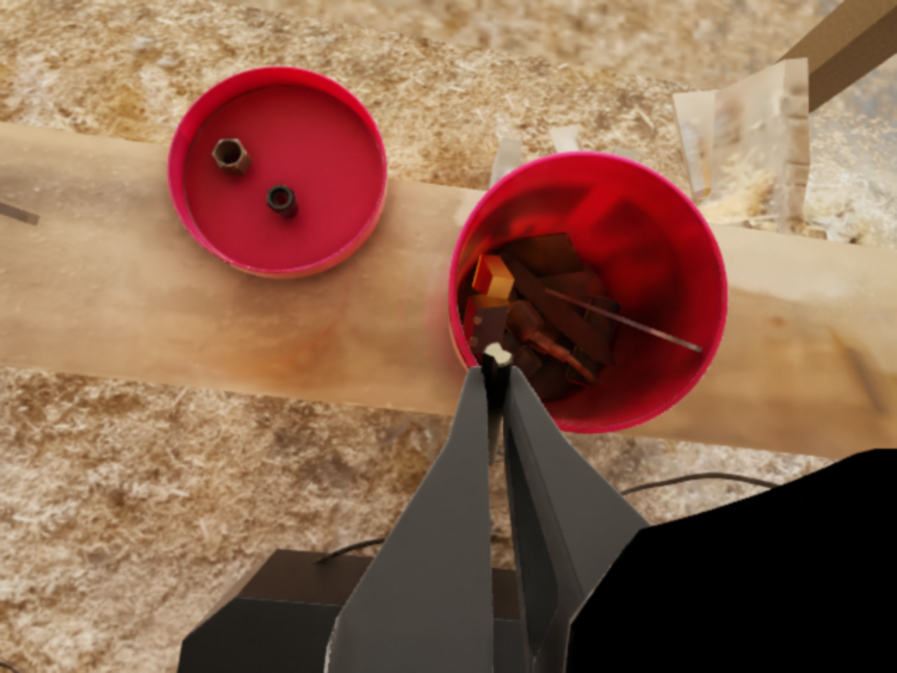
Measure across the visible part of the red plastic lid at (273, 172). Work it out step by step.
Real size ≈ 12.0 cm
Edges: (167, 172), (386, 172)
Size in pixels = 386 - 167 = 219 px
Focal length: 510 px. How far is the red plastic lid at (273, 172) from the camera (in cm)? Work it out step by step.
Depth = focal length × real size / size in pixels = 510 × 12.0 / 219 = 27.9 cm
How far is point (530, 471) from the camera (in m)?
0.096
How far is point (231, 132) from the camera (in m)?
0.296
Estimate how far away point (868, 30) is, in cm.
62.3
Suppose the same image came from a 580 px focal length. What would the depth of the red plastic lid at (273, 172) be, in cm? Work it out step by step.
Depth = focal length × real size / size in pixels = 580 × 12.0 / 219 = 31.8 cm
